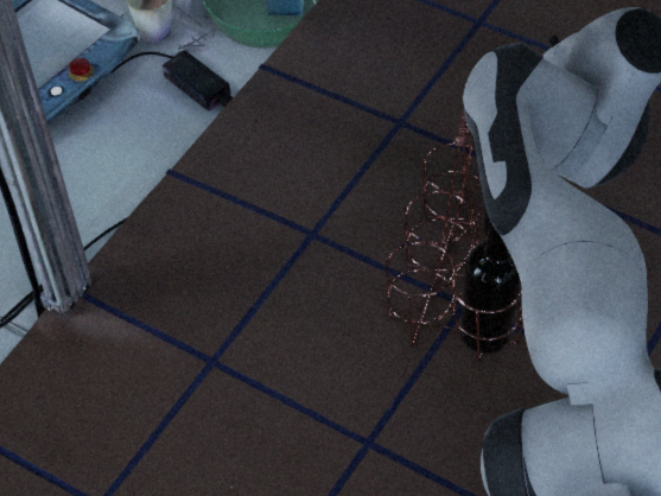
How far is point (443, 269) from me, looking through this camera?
2.13 m.
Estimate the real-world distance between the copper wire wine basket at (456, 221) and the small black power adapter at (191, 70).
0.58 m.
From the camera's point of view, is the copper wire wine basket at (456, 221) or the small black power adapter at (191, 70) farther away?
The small black power adapter.
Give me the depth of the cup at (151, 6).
2.63 m.
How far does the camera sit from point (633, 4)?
2.50 m.
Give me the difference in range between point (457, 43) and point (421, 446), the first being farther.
0.43 m.
